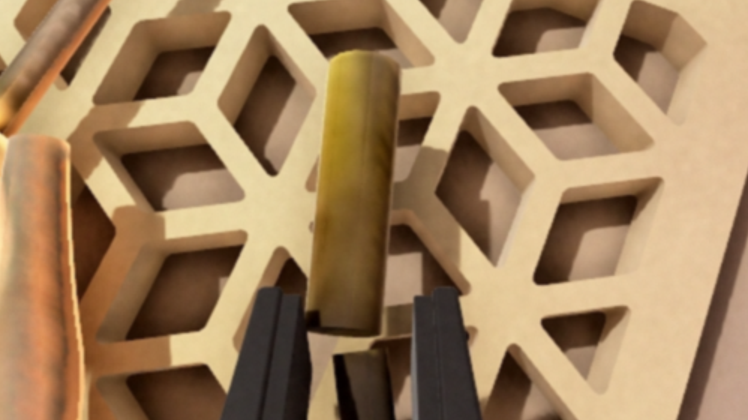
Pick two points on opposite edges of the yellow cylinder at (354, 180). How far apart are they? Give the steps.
Physical span: about 5.3 cm
Endpoints: (342, 335), (365, 51)
Apparent span = sqrt((365 - 342)^2 + (335 - 51)^2) = 285 px
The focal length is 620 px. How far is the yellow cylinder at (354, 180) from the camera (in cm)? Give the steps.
Distance from the camera = focal length * physical span / apparent span = 620 * 5.3 / 285 = 11.5 cm
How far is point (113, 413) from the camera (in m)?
0.133
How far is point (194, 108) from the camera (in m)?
0.149
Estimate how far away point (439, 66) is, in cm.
15.2
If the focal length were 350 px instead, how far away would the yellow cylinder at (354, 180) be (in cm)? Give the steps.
Distance from the camera = focal length * physical span / apparent span = 350 * 5.3 / 285 = 6.5 cm
